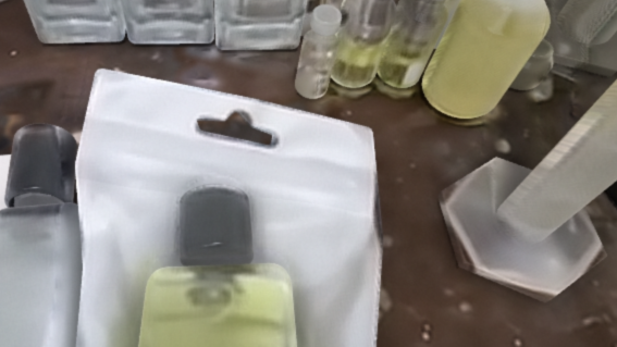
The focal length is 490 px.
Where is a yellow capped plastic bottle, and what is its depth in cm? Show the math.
Position in the image: (457, 66)
Edges: (448, 23), (526, 62)
Size in the image = sqrt((526 - 448)**2 + (62 - 23)**2) = 87 px
Physical size ~ 2.9 cm
Depth = focal length * physical size / size in the image = 490 * 2.9 / 87 = 16.3 cm
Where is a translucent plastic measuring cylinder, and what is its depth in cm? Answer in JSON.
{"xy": [497, 210], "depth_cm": 16.7}
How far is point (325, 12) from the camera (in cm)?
16.8
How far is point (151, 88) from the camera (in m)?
0.14
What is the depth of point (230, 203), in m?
0.12
